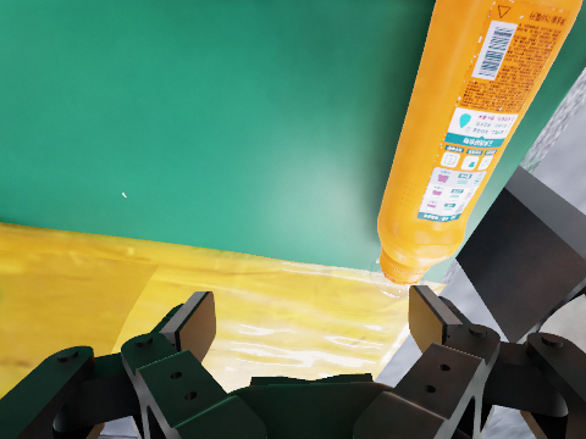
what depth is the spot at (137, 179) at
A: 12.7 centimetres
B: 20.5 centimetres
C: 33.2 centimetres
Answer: C
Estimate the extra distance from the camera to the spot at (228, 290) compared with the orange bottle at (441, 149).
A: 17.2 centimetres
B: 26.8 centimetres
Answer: A
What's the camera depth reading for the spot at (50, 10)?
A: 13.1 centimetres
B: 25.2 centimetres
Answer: B
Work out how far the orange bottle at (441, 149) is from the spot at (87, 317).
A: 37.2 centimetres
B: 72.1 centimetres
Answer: A
